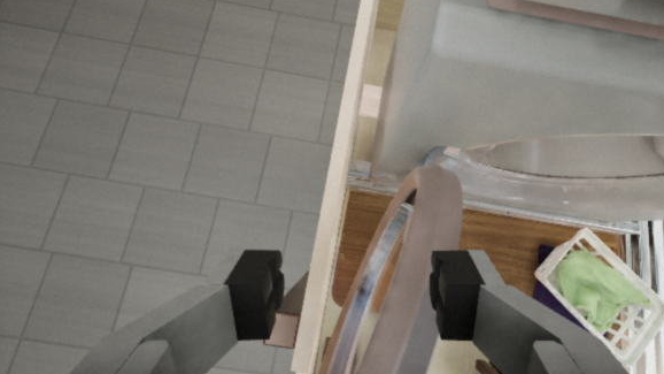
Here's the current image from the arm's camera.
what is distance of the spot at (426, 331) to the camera Looks like 144 mm.
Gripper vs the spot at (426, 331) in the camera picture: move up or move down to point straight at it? Down, as the camera sees it.
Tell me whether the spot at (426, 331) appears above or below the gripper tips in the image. The spot at (426, 331) appears below the gripper tips in the image.
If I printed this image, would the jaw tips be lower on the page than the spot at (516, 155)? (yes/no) Yes.
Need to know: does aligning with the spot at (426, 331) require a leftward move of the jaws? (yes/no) no
